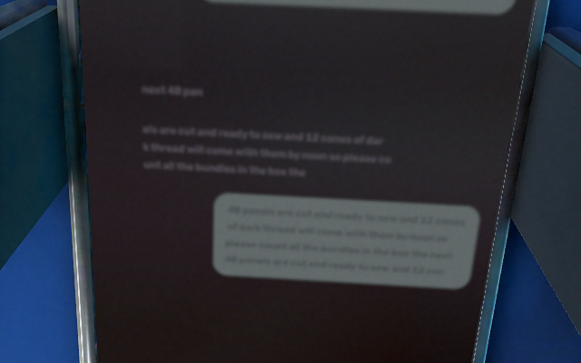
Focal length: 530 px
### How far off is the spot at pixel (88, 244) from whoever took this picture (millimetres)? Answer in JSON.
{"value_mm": 93}

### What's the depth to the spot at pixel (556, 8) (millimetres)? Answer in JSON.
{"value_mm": 95}

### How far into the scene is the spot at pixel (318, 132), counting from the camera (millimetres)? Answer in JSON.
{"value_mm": 87}

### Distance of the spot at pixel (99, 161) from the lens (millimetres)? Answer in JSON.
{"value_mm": 89}

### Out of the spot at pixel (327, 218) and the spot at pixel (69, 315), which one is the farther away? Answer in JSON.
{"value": "spot at pixel (69, 315)"}

